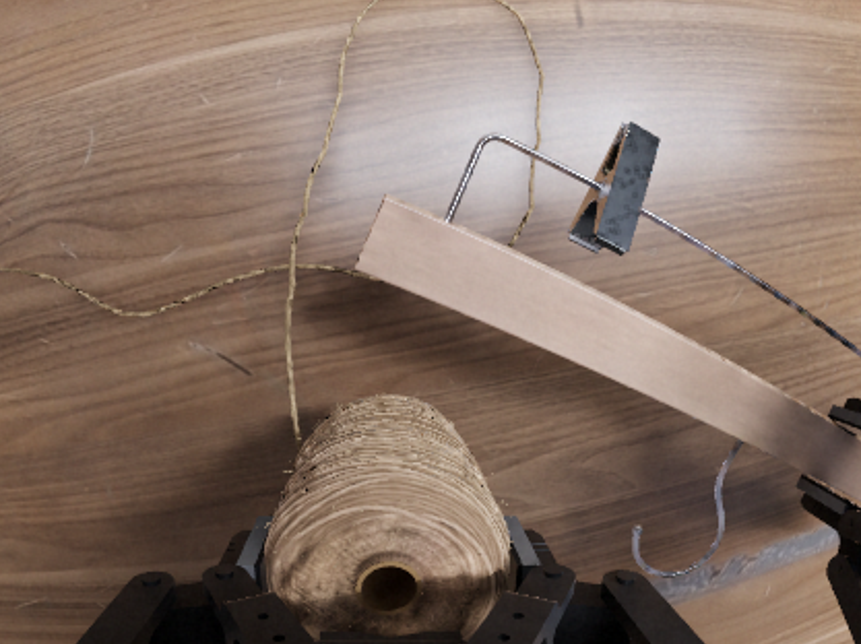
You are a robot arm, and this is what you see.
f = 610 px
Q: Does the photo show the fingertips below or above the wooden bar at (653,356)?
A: In the photo, the fingertips are below the wooden bar at (653,356).
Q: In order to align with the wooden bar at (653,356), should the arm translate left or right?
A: I'd say right.
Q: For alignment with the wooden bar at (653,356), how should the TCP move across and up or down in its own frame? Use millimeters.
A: You'd move 99 millimeters to the right and 57 millimeters up.
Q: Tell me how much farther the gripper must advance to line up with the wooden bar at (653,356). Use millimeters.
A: Something like 31 millimeters.
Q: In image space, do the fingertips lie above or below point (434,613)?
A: In the picture, the fingertips are above point (434,613).
